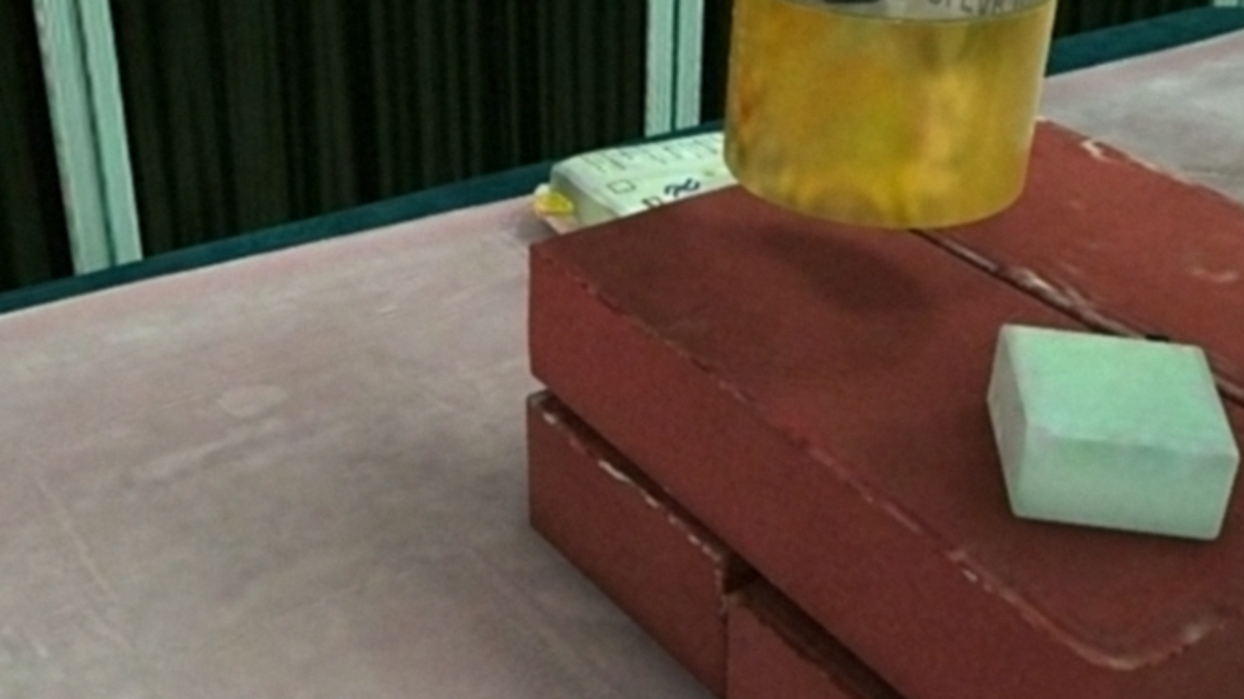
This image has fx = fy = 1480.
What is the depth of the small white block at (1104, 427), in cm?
36.2
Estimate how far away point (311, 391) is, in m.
0.628
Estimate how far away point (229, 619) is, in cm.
49.3
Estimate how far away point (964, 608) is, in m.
0.348
